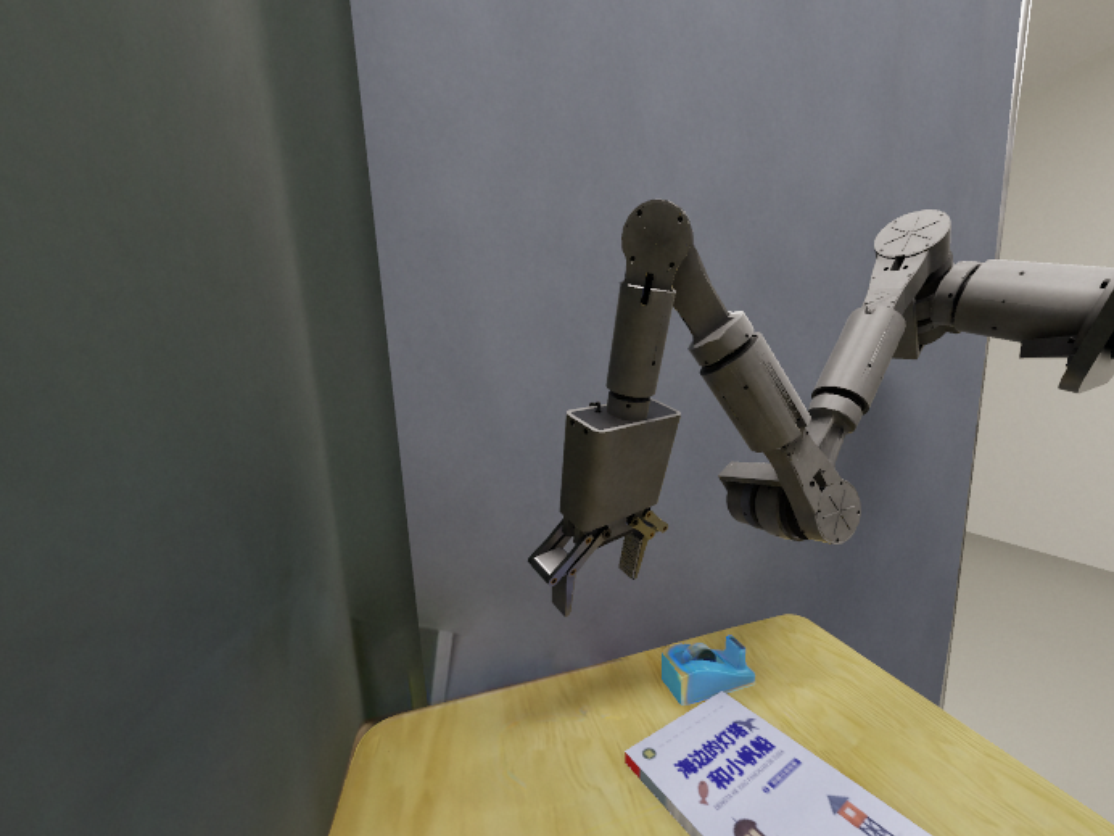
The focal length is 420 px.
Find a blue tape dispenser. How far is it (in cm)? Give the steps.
Position in the image: (734, 667)
Edge pixels: (663, 680), (744, 655)
Apparent size = √((744 − 663)² + (680 − 655)²) = 85 px
Physical size ≈ 10.4 cm
Depth = focal length × physical size / apparent size = 420 × 10.4 / 85 = 51.4 cm
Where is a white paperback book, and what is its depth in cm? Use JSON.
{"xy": [723, 798], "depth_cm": 36.0}
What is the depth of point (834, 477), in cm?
38.8
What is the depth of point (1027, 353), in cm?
44.9
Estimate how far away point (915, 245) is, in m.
0.49
